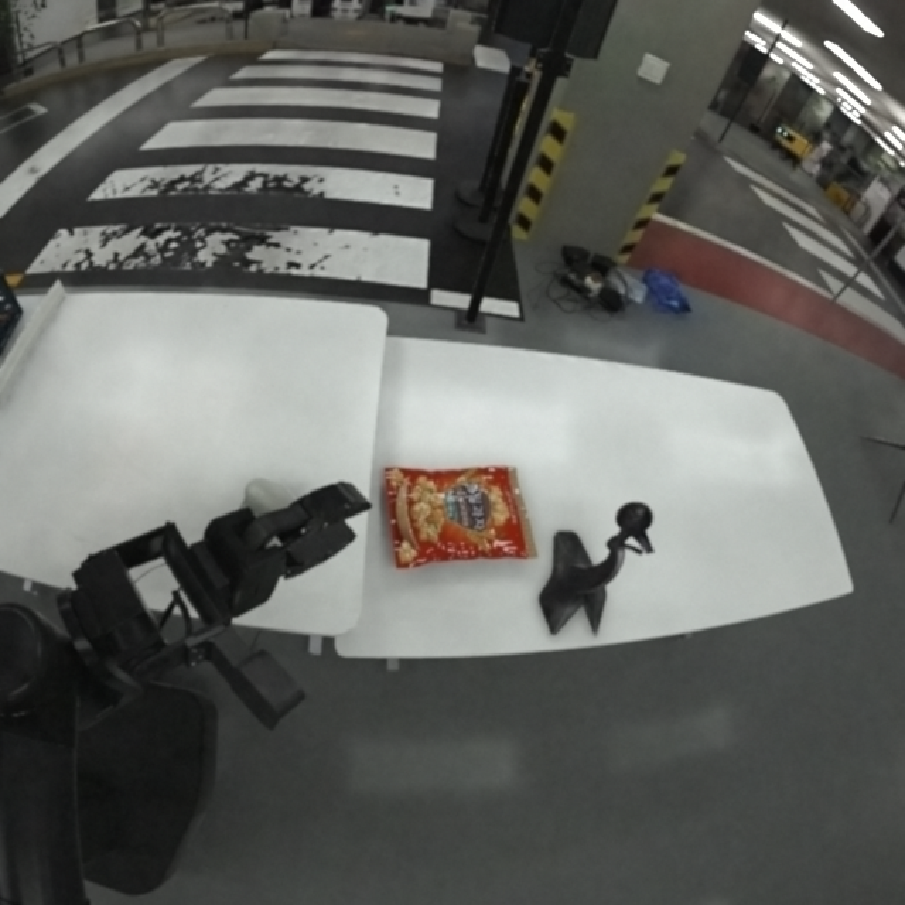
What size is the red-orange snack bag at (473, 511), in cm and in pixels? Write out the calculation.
True size: about 21.3 cm
Edge pixels: (389, 518), (525, 507)
Size in pixels = sqrt((525 - 389)^2 + (518 - 507)^2) = 136 px
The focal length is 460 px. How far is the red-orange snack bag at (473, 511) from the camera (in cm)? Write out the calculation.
Depth = focal length * true size / size in pixels = 460 * 21.3 / 136 = 72.0 cm
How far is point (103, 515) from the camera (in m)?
0.558
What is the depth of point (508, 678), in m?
1.274
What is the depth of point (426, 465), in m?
0.762
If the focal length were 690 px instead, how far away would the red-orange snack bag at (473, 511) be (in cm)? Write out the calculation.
Depth = focal length * true size / size in pixels = 690 * 21.3 / 136 = 108.1 cm
